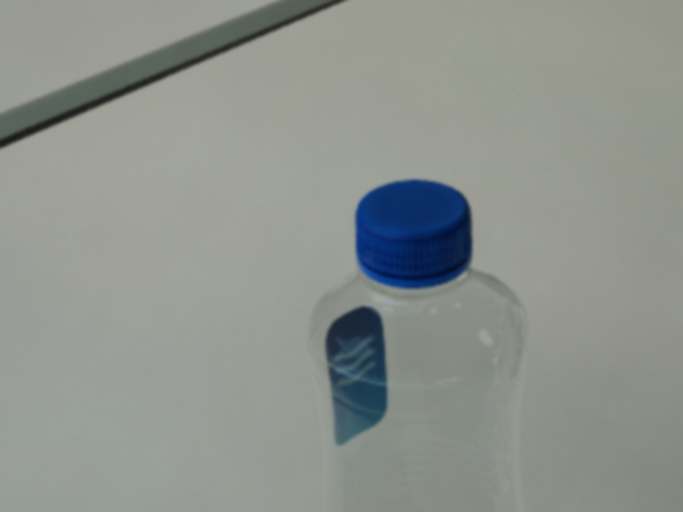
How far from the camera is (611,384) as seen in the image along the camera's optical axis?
1.709 feet

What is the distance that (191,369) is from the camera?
0.543m

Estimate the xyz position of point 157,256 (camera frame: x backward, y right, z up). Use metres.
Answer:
(-0.618, -0.088, 0.000)

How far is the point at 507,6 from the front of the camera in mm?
847

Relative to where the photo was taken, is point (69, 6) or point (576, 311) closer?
point (576, 311)

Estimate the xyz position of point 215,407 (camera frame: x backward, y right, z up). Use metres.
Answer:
(-0.521, -0.051, -0.061)

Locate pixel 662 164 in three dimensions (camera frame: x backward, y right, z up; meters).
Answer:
(-0.664, 0.160, 0.046)

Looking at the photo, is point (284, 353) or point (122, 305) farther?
point (122, 305)

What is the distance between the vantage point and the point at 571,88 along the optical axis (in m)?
0.742

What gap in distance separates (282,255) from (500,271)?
0.101 metres

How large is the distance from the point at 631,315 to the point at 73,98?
0.391 meters

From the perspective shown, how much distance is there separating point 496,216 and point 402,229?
11.45 inches

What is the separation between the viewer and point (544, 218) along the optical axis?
0.627 meters

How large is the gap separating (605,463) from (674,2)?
0.437m

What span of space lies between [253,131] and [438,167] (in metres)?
0.112

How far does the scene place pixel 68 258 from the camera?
62.1cm

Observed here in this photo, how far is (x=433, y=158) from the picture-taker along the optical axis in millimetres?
683

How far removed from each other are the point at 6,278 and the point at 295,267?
13.8 cm

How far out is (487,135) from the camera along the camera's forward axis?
701 mm

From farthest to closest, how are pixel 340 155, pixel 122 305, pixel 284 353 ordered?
pixel 340 155, pixel 122 305, pixel 284 353

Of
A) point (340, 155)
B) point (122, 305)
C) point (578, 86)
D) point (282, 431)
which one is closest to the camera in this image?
point (282, 431)

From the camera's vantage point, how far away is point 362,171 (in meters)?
0.676

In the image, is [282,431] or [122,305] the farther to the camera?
[122,305]
